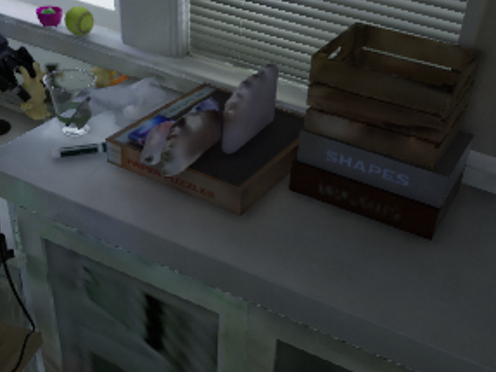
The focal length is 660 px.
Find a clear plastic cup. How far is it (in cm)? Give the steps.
Pixel: (76, 99)
Endpoints: (69, 69), (69, 136)
Span in pixels = 136 − 69 = 67 px
Actual span ≈ 12.9 cm
Depth = focal length × actual span ÷ span in pixels = 660 × 12.9 ÷ 67 = 127.1 cm
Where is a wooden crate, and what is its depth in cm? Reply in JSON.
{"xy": [356, 87], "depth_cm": 104.2}
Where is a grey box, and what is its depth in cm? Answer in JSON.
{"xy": [434, 184], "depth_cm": 105.4}
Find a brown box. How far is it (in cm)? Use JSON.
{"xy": [344, 187], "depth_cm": 112.8}
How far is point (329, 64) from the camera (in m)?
1.045
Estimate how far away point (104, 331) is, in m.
1.326
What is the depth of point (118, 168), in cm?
119.7
